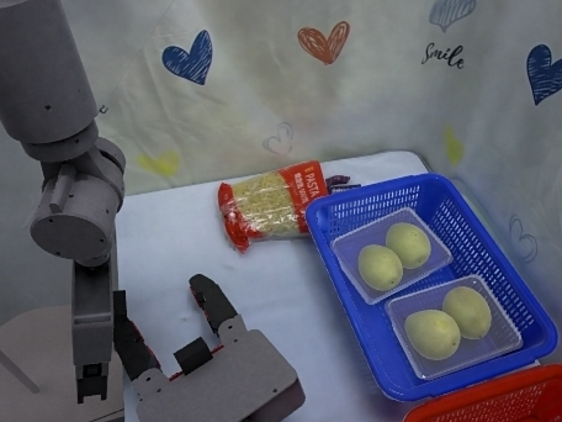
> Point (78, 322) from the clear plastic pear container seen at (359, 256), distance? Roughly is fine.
Approximately 0.42 meters
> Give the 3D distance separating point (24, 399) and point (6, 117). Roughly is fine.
Approximately 1.36 meters
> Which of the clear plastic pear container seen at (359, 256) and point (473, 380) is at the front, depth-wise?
Point (473, 380)
